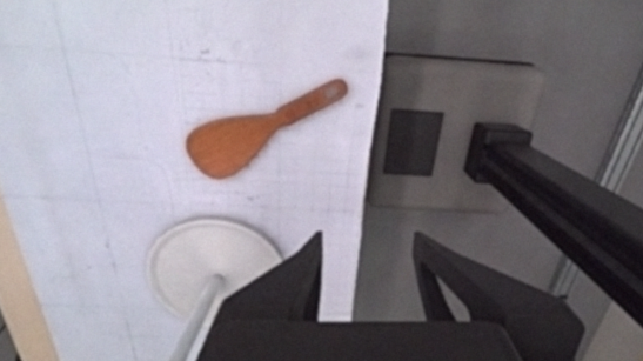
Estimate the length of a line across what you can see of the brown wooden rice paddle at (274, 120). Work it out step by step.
Physical size: about 22.2 cm
Edges: (192, 162), (346, 85)
Apparent size = sqrt((346 - 192)^2 + (162 - 85)^2) = 172 px
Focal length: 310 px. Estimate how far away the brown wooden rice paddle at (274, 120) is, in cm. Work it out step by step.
Depth = focal length * physical size / apparent size = 310 * 22.2 / 172 = 40.0 cm
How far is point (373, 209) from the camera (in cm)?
119.8
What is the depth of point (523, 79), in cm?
84.2
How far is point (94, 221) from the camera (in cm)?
44.2
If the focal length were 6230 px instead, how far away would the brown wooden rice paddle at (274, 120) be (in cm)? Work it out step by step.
Depth = focal length * physical size / apparent size = 6230 * 22.2 / 172 = 804.1 cm
